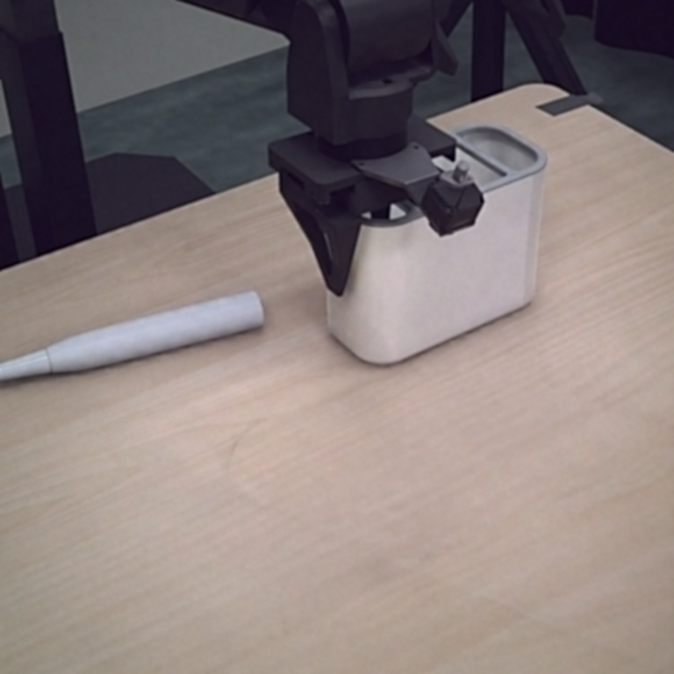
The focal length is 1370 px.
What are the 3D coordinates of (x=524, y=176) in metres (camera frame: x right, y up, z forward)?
(0.120, 0.103, 0.876)

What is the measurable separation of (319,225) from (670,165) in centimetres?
36.7

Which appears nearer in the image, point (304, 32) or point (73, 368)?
point (304, 32)

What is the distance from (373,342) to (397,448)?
0.083 metres

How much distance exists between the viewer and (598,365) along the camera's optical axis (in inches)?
35.32

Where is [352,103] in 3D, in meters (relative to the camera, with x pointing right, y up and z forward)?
(0.009, 0.133, 0.781)

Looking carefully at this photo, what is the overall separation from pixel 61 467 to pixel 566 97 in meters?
0.589

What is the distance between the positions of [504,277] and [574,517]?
197 mm

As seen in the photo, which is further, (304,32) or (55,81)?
(55,81)

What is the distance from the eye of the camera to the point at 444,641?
0.718 meters

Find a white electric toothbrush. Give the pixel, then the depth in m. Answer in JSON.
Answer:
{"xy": [239, 314], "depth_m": 0.927}

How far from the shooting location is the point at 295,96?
0.812 metres

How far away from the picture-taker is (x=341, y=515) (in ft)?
2.611

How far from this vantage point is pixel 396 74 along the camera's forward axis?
31.52 inches

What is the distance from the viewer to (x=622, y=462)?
82.2 centimetres

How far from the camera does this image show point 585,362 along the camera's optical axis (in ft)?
2.953

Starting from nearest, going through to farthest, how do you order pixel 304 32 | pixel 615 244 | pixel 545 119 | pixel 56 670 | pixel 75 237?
pixel 56 670, pixel 304 32, pixel 615 244, pixel 545 119, pixel 75 237

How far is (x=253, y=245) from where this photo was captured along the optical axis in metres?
1.029
